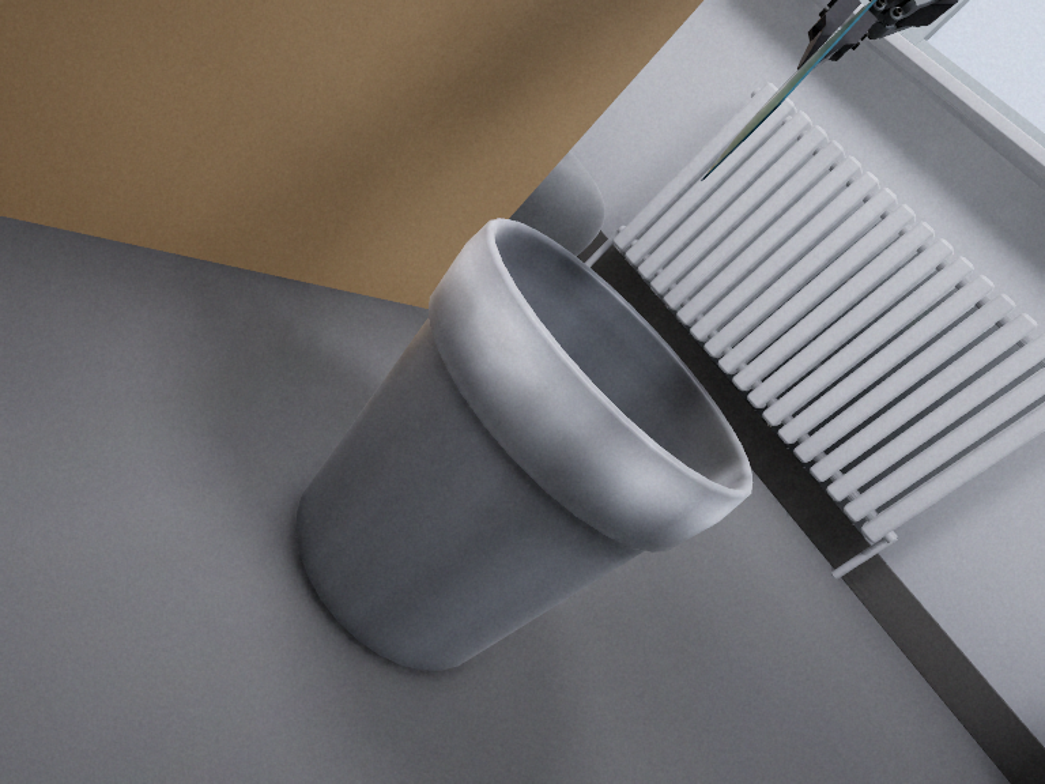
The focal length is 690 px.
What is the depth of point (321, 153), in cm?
71.2
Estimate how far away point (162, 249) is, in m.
0.695
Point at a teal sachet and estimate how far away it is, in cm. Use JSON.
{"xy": [746, 131], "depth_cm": 43.0}
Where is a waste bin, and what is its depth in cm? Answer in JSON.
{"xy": [543, 440], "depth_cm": 41.0}
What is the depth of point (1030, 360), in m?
1.491
